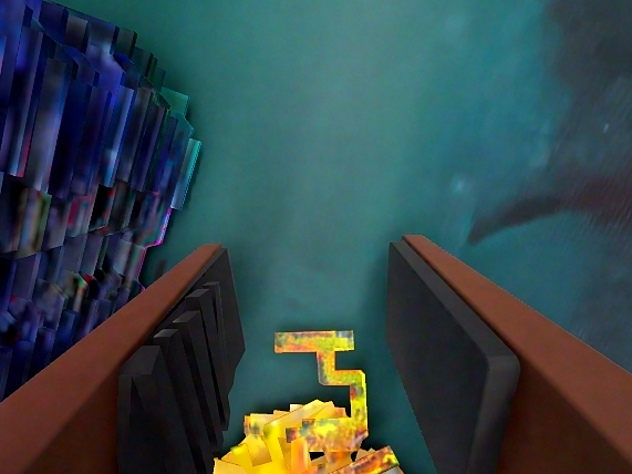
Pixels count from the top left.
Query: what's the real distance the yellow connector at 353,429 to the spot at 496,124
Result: 8.5 cm
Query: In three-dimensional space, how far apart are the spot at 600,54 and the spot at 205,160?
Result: 9.9 cm
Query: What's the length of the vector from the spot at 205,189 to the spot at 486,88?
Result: 7.4 cm
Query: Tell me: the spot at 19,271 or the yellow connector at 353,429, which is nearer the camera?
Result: the spot at 19,271
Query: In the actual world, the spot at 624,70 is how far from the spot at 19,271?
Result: 13.5 cm
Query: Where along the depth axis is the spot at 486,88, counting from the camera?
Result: 7.0 cm
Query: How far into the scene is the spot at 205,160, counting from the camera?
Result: 7.0 cm
